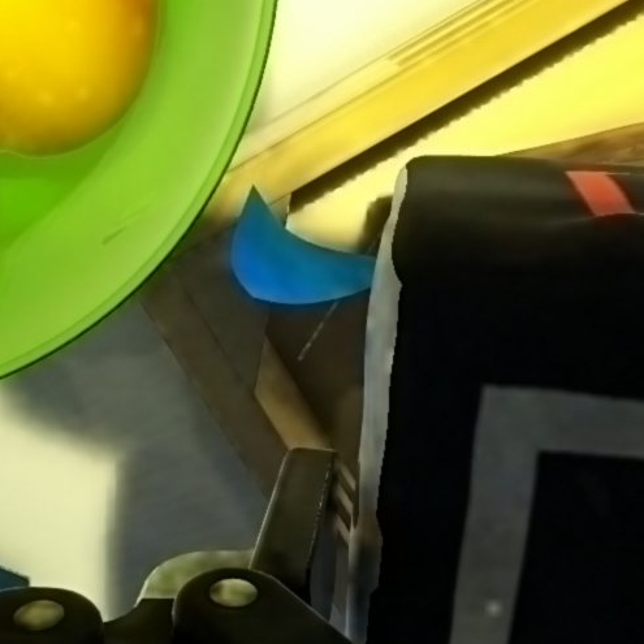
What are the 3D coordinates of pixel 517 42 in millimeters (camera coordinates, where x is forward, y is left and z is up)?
(199, -34, 49)

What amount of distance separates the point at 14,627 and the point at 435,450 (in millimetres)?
50

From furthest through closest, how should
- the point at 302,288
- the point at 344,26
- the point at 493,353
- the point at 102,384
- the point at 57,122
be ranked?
the point at 102,384 > the point at 344,26 > the point at 57,122 > the point at 302,288 > the point at 493,353

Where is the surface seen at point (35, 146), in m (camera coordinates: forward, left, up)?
(0.208, 0.052, 0.032)

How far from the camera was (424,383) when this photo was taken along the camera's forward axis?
130 millimetres

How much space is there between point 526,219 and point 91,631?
0.075 m

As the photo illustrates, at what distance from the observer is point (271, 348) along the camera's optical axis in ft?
0.858

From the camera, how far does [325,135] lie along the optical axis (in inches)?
7.95

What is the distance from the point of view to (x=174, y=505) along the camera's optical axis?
278 mm

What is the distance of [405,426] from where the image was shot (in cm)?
13.1

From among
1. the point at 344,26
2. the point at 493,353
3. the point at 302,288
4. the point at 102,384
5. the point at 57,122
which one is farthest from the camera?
the point at 102,384

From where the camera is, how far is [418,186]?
167 mm

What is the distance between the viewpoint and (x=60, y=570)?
0.924 feet

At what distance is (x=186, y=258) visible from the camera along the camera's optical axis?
0.208m

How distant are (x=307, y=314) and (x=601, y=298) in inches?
5.54

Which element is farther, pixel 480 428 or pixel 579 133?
pixel 579 133

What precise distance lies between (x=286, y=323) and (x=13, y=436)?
71 millimetres

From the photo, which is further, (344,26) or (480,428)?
(344,26)

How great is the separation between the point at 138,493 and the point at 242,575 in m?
0.164

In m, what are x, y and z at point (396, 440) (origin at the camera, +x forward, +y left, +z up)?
(0.132, -0.009, -0.014)

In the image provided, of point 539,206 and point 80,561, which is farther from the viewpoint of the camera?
point 80,561

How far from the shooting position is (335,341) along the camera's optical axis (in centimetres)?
26.5

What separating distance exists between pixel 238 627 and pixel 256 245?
0.060 m
